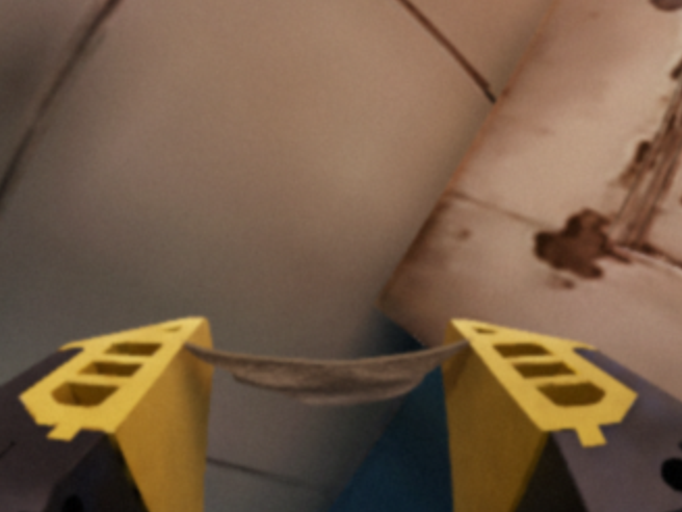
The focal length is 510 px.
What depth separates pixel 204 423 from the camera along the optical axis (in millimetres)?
113

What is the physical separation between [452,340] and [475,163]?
0.745ft

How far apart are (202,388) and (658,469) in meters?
0.094

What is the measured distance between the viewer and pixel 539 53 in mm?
320

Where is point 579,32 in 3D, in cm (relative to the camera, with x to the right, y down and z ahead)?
(16.2, -14.9, 29.9)

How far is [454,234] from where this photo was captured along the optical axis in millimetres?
306

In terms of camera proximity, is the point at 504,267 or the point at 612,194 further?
the point at 504,267

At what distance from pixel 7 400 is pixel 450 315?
0.792ft

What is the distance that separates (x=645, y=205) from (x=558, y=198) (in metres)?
0.049

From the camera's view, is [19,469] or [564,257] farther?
[564,257]

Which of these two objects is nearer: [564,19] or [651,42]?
[651,42]

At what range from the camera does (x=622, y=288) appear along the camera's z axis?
0.210 meters

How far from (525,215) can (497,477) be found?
0.218 m

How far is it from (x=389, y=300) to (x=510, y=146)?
123mm

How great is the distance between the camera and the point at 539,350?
3.89 inches

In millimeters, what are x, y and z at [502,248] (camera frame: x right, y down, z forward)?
(89, -4, 274)

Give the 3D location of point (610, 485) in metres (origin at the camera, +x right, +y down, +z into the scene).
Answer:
(0.033, 0.028, 0.052)

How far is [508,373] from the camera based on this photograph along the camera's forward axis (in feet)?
0.272

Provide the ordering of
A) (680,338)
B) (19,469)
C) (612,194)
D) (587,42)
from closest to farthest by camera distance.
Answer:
(19,469) → (680,338) → (612,194) → (587,42)

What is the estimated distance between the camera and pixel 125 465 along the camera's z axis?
6.4 cm

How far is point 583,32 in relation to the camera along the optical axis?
0.973 ft

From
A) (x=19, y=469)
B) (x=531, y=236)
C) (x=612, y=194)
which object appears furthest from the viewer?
(x=531, y=236)

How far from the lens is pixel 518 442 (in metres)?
0.069
